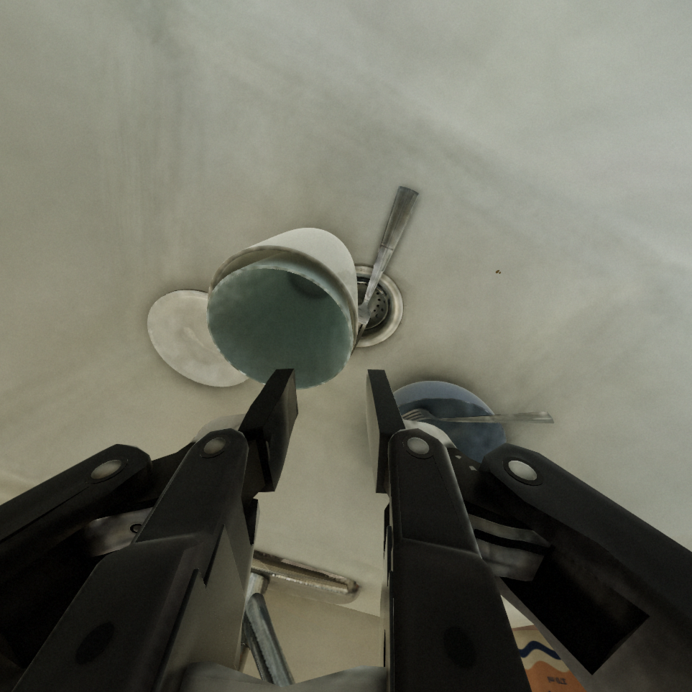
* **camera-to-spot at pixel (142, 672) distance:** 21mm
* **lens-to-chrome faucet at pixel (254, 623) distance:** 208mm
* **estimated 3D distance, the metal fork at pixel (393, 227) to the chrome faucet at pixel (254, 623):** 391mm
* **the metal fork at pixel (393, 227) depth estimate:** 249mm
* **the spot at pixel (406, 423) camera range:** 68mm
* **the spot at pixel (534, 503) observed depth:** 40mm
